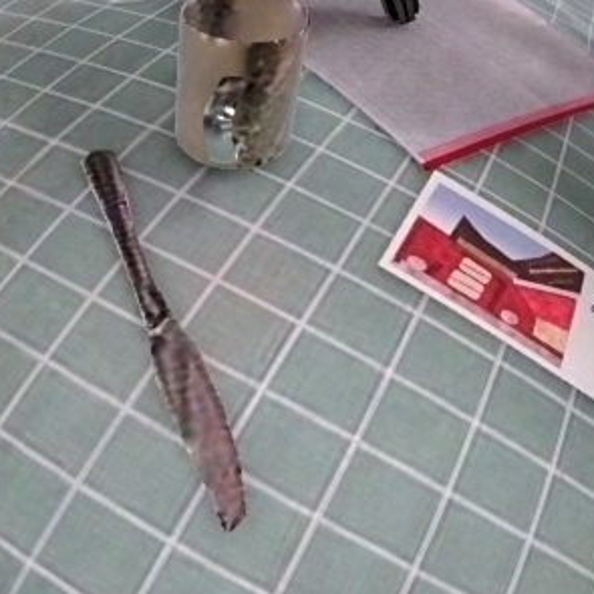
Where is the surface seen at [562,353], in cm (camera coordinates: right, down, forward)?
(14.7, 2.5, 27.6)

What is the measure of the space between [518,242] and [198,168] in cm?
19.3

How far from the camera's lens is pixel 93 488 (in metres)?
0.203

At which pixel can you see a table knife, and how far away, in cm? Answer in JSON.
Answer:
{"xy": [214, 452], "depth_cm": 21.7}

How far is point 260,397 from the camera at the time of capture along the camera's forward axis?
0.774ft

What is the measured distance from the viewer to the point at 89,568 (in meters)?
0.185

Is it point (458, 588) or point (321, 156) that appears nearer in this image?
point (458, 588)

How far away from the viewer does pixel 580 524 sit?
0.741 feet

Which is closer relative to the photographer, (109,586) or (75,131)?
(109,586)

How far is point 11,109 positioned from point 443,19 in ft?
1.227

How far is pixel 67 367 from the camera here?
23.0 centimetres

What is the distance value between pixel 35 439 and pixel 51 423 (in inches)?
0.40

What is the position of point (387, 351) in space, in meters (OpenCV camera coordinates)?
(0.044, 0.026, 0.259)

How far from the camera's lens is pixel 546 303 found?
0.962 feet

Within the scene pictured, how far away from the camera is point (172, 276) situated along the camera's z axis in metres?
0.263

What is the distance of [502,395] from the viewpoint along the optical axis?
10.11 inches

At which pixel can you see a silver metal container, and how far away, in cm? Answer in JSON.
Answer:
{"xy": [222, 85], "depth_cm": 25.1}

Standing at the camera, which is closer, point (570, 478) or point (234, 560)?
point (234, 560)

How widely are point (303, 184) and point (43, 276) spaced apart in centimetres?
15.0
